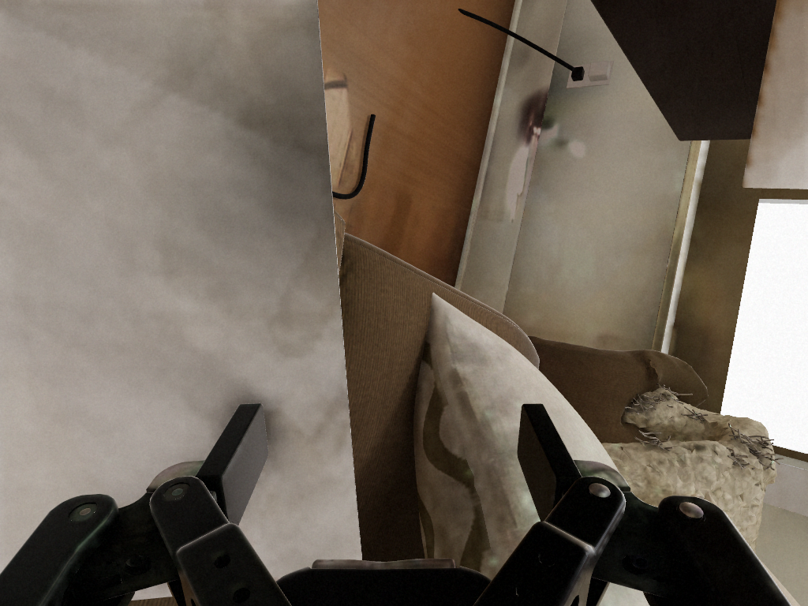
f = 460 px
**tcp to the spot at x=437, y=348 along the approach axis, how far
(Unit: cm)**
25.3 centimeters

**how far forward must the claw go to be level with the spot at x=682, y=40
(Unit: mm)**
32 millimeters

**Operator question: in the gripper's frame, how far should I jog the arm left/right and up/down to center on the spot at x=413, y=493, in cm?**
right by 1.4 centimeters, then down by 24.5 centimeters

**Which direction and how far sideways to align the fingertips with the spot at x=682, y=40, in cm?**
right by 9.8 centimeters

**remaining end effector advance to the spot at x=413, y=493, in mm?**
229 millimeters

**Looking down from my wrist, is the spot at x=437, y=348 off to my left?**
no

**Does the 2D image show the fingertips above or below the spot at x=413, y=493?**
above

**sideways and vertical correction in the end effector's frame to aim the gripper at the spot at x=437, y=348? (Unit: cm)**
right by 3.5 centimeters, then down by 9.5 centimeters

